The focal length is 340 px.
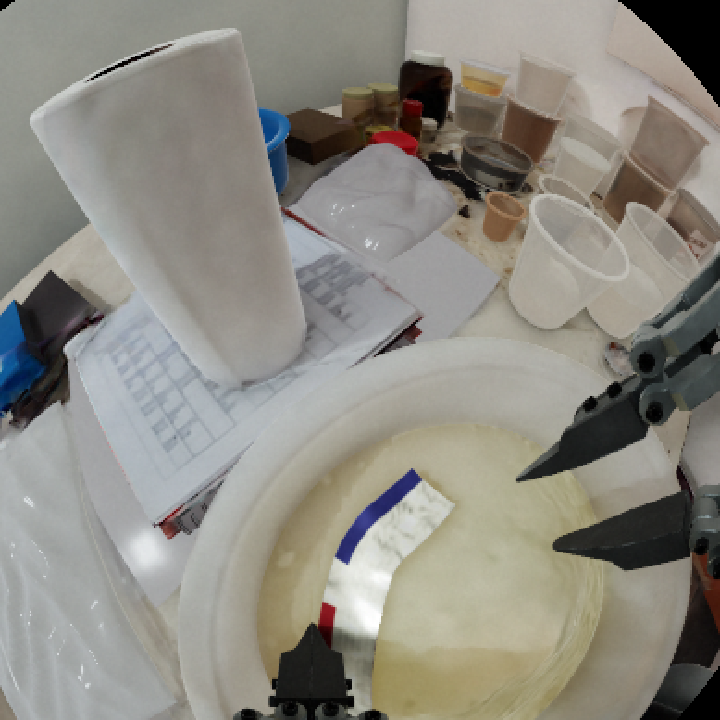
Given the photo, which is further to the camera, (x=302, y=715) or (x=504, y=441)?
(x=504, y=441)

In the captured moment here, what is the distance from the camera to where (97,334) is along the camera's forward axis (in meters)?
0.27

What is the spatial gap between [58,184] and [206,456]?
0.64 metres

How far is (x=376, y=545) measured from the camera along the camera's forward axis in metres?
0.14

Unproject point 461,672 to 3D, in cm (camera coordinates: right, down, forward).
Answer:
(4.8, 12.4, 9.1)

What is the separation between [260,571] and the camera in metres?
0.14

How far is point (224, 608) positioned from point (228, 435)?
14.5 centimetres

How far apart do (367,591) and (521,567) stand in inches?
2.75

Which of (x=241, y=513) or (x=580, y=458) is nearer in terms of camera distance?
(x=580, y=458)

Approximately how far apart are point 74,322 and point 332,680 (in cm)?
37.1

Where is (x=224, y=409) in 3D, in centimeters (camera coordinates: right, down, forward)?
(-10.3, 3.8, 24.3)

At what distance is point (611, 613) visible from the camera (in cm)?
12.8

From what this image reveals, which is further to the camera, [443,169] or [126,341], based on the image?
[443,169]

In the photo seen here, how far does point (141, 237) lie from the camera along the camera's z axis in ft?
0.39

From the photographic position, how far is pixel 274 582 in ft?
0.46

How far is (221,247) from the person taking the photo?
0.14m

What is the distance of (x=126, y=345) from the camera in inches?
10.45
